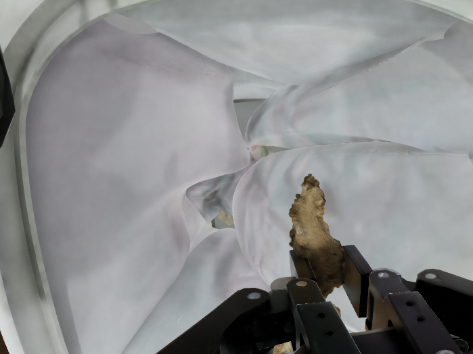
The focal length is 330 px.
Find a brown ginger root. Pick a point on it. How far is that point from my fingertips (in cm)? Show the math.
Where the fingertips would meet: at (322, 264), depth ≈ 17.0 cm
Brown ginger root: at (325, 267), depth ≈ 15.7 cm
Ahead = object depth − fingertip depth = 15.7 − 17.0 = -1.3 cm
Right of the fingertips ≈ 0.0 cm
Down from the fingertips ≈ -0.1 cm
Total distance = √(ahead² + right² + down²) = √((-1.3)² + 0.0² + (-0.1)²) = 1.3 cm
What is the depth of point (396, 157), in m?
0.238
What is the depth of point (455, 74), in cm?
18.7
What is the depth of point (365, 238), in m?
0.260
